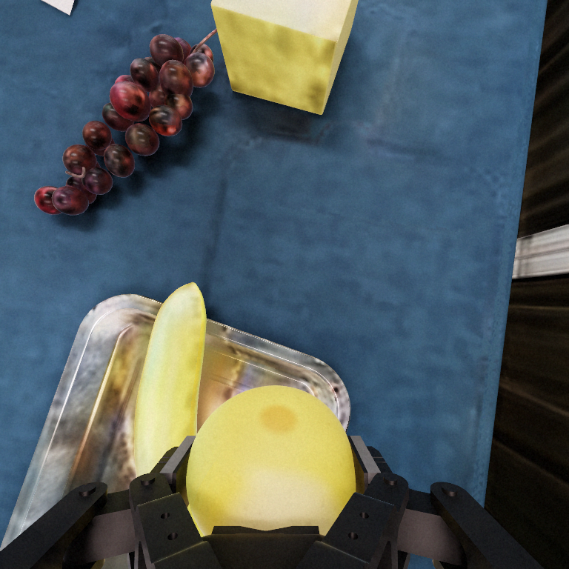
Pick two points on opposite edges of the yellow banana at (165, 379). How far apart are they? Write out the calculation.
Real span ≈ 3.5 cm
Endpoints: (140, 377), (200, 382)
Span in pixels = √((200 − 140)² + (382 − 377)²) = 60 px
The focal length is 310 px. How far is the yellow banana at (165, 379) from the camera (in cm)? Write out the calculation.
Depth = focal length × real span / span in pixels = 310 × 3.5 / 60 = 18.1 cm
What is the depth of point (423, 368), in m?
0.22
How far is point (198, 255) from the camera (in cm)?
22.2
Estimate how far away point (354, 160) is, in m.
0.23
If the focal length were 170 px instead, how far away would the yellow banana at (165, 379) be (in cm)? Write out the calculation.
Depth = focal length × real span / span in pixels = 170 × 3.5 / 60 = 9.9 cm
